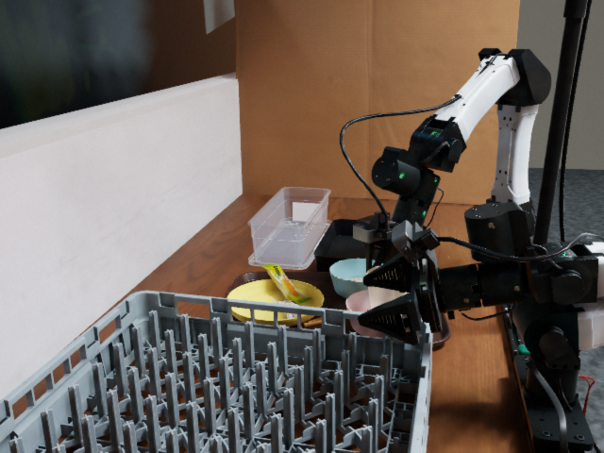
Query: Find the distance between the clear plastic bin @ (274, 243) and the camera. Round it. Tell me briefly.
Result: It's 53 in away.
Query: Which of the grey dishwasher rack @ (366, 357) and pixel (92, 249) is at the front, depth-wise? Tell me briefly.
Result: Pretty sure it's the grey dishwasher rack @ (366, 357).
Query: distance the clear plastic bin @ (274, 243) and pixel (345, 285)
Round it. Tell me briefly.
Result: 9 in
